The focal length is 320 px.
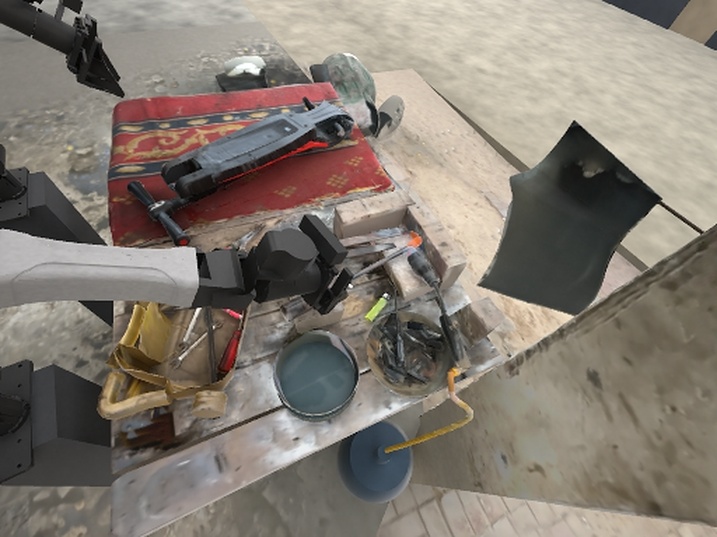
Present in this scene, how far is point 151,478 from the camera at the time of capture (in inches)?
20.16

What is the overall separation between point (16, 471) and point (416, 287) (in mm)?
758

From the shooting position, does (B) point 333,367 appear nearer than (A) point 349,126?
Yes

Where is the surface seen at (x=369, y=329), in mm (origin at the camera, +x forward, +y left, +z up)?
(706, -23, -135)

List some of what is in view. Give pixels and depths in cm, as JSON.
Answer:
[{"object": "metal bowl", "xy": [446, 362], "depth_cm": 64.9}, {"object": "brick", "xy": [446, 269], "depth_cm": 71.3}, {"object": "dark body panel", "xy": [586, 213], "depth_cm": 63.8}, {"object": "blue-grey scooter deck", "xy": [212, 175], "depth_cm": 80.4}]

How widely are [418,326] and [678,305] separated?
1.338 feet

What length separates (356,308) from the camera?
73.3 centimetres

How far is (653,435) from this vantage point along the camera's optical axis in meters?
0.427

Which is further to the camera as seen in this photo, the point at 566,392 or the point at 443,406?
the point at 443,406

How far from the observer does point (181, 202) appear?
830 mm

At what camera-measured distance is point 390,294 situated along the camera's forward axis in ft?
2.505

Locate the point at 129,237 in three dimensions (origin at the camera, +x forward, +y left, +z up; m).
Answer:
(0.781, 0.561, 0.077)

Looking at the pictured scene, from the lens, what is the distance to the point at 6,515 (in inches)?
40.88

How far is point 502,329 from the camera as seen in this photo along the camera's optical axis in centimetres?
215.8

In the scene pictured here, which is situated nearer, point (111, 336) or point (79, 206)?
point (111, 336)

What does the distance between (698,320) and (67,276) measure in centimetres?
67.0

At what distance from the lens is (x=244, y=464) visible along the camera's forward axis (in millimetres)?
535

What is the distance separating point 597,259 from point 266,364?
2.245ft
